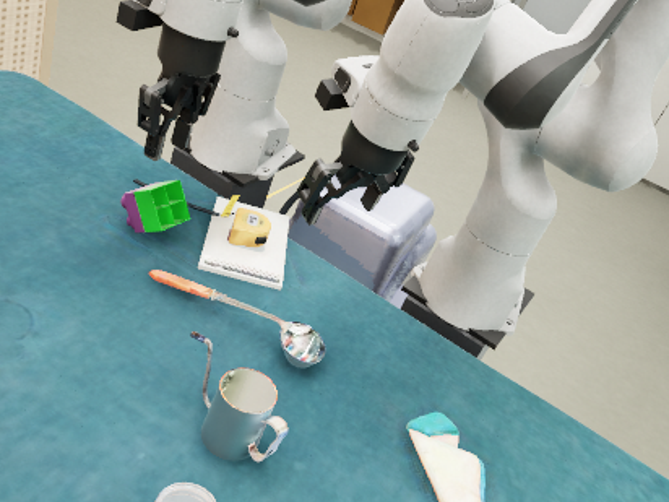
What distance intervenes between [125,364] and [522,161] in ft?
1.96

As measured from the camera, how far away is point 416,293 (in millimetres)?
1147

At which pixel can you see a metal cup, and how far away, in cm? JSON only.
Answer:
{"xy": [239, 413], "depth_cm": 73.7}

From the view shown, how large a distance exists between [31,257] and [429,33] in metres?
0.59

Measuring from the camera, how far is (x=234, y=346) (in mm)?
923

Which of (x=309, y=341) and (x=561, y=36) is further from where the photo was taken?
(x=309, y=341)

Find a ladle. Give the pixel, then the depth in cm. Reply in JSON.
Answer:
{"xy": [309, 351], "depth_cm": 95.1}

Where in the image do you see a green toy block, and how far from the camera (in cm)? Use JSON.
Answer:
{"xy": [172, 208], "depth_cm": 106.9}

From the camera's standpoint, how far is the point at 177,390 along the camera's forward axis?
83.3 cm

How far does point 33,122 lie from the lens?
119.4 cm

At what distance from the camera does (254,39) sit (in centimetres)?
115.6

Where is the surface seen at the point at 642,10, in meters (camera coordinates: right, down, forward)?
(0.387, -0.303, 0.932)

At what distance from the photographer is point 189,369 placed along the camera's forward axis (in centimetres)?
86.6

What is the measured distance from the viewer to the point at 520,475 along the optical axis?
0.91 metres

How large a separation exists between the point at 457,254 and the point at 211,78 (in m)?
0.45

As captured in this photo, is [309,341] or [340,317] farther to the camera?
[340,317]

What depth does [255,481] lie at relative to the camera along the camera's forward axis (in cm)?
76.9

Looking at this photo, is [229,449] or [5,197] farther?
[5,197]

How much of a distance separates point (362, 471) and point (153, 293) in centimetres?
36.1

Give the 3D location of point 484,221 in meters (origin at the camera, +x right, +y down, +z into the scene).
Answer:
(0.216, -0.042, 1.052)

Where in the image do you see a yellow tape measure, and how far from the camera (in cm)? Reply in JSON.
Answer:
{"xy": [249, 229], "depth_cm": 107.2}
